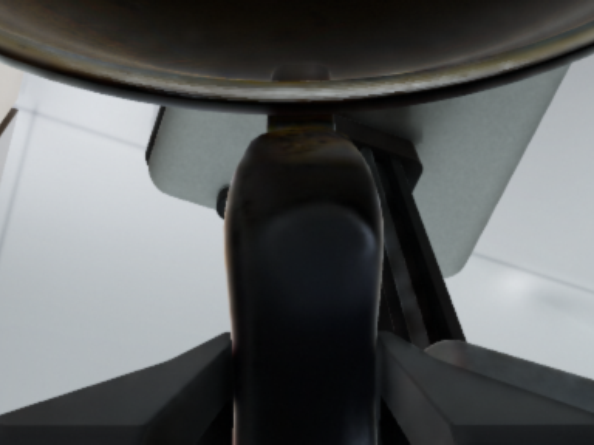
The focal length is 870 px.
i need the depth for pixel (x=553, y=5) 242 mm.
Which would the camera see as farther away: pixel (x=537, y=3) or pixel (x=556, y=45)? Pixel (x=537, y=3).
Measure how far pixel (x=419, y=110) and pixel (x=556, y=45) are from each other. 940 mm.
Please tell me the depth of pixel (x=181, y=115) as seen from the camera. 1109 mm.
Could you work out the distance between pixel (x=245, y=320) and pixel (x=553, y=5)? 144 mm.
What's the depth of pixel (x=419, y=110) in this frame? 1114 mm.
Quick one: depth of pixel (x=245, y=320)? 151 mm.
